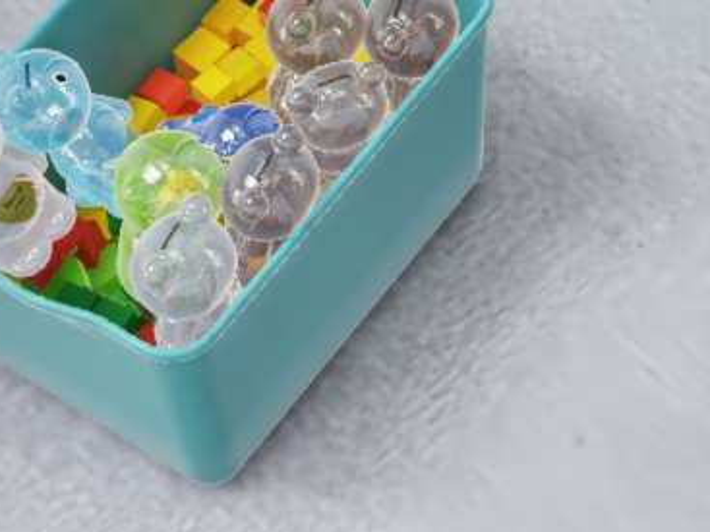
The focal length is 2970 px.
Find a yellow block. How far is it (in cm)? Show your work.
Location: (207, 51)
Edge pixels: (180, 71), (218, 37)
Size in pixels = √((218 − 180)² + (71 − 37)²) = 51 px
Physical size ≈ 4.2 cm
Depth = focal length × physical size ÷ size in pixels = 2970 × 4.2 ÷ 51 = 244.6 cm
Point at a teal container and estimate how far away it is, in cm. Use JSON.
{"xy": [236, 364], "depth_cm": 218.1}
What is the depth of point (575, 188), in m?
2.434
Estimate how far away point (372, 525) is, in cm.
228.0
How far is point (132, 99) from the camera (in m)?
2.400
